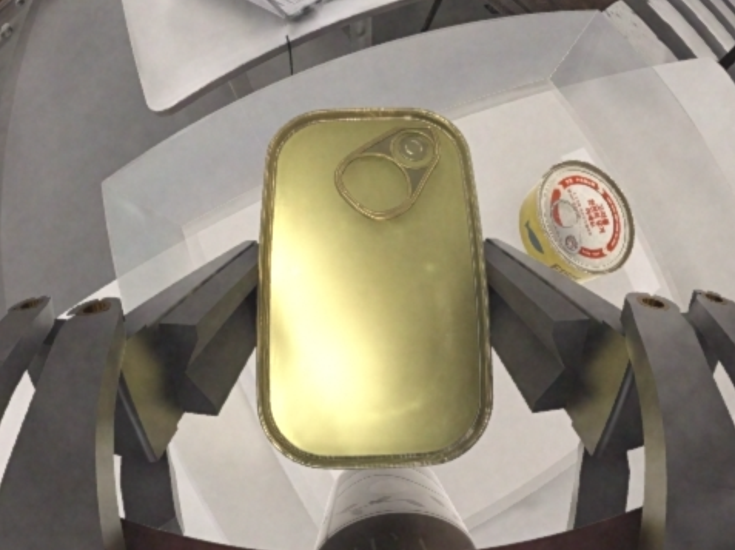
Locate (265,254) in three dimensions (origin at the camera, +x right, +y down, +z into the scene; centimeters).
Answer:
(-2.7, -0.5, 9.2)

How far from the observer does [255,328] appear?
8.8 cm

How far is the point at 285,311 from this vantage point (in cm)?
9.0

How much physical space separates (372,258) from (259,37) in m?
0.457

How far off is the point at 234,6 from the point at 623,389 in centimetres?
60.9

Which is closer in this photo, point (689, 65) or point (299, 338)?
point (299, 338)

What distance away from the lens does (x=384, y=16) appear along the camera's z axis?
4.096 ft

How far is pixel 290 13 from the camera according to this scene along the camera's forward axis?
38.8cm

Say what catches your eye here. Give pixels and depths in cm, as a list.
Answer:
- rectangular gold topped container [385,225]: 9.5 cm
- food can [558,208]: 19.3 cm

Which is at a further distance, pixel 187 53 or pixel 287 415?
pixel 187 53

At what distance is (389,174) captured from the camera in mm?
99

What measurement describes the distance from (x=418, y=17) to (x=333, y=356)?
5.322 ft

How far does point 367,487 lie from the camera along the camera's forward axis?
0.134 meters

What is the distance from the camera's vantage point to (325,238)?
3.72 inches

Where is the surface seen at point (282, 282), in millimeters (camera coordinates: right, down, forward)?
(-22, 2, 92)

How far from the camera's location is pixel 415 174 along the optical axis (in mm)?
97

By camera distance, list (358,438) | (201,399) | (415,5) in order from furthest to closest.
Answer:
(415,5) → (358,438) → (201,399)

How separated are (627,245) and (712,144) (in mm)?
257
